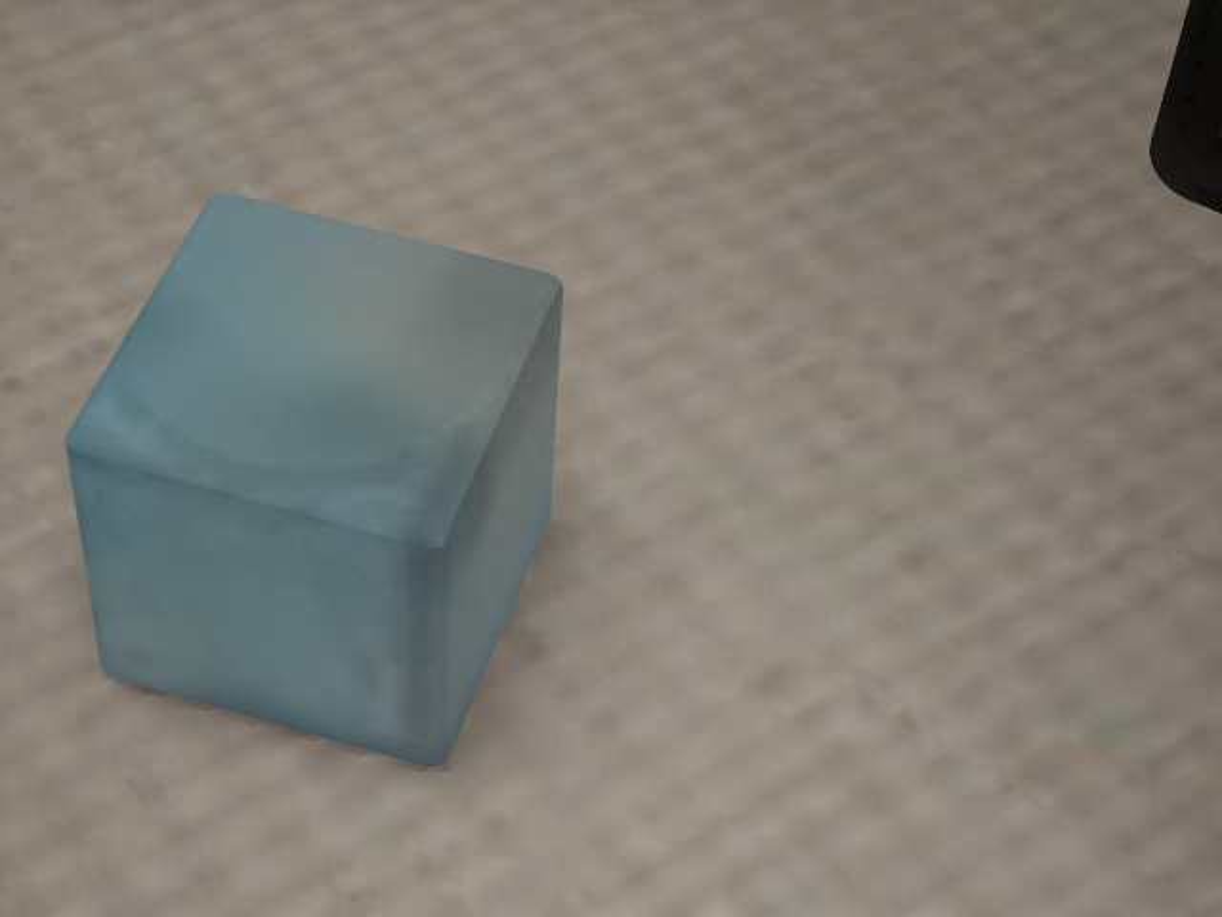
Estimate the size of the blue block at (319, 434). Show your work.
Real size ≈ 6.9 cm
Edges: (240, 714), (377, 229)
Apparent size = √((377 - 240)² + (714 - 229)²) = 504 px
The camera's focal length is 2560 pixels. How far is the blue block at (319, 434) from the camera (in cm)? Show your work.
Distance = focal length · real size / apparent size = 2560 · 6.9 / 504 = 35.0 cm
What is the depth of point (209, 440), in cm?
32.2
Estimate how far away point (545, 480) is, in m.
0.367
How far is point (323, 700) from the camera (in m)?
0.345
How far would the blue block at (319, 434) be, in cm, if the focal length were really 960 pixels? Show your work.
Distance = focal length · real size / apparent size = 960 · 6.9 / 504 = 13.1 cm
